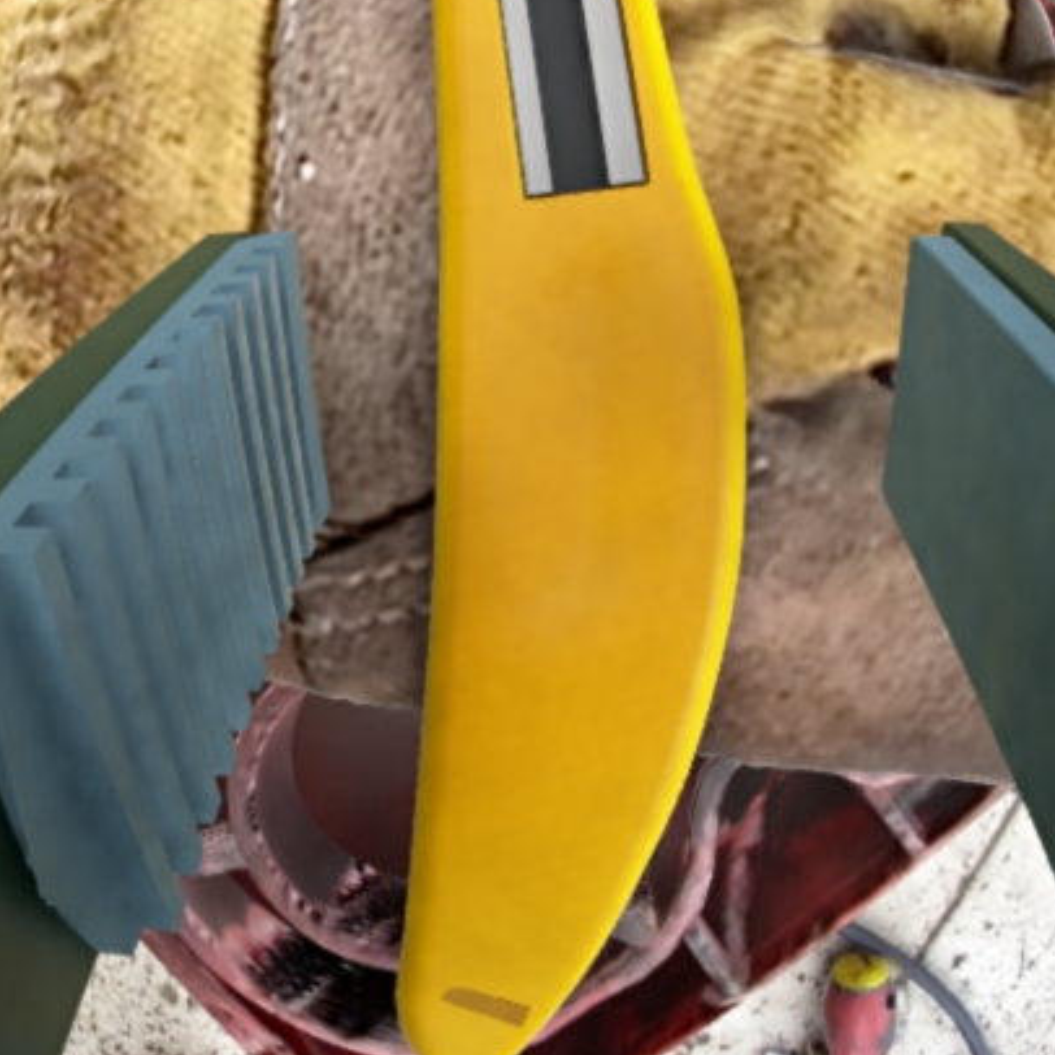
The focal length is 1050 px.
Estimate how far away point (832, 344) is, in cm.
9.3
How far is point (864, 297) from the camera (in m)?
0.093
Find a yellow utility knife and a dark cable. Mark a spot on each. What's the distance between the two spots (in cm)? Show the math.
Yellow utility knife: pixel (536, 45), depth ≈ 8.9 cm
Dark cable: pixel (978, 1045), depth ≈ 38.9 cm
Gap in the image plane ≈ 35.3 cm
Depth gap = 38.9 − 8.9 = 30.0 cm
Straight-line distance = √(gap in the image plane² + depth gap²) = √(35.3² + 30.0²) = 46.3 cm
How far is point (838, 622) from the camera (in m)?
0.097
